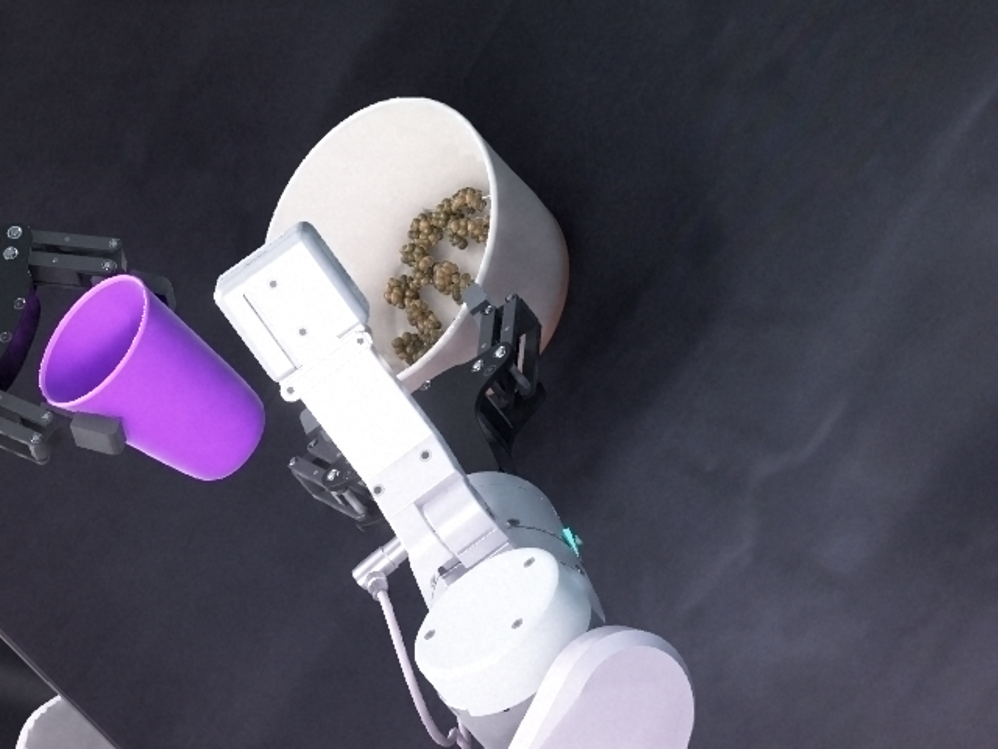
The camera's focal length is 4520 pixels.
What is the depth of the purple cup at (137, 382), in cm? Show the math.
Actual size ≈ 9.6 cm
Edges: (67, 315), (232, 472)
Size in pixels = √((232 - 67)² + (472 - 315)²) = 228 px
Distance = focal length × actual size / size in pixels = 4520 × 9.6 / 228 = 190.3 cm
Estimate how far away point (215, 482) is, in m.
2.026
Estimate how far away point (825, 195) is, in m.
1.836
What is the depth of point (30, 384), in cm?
212.9
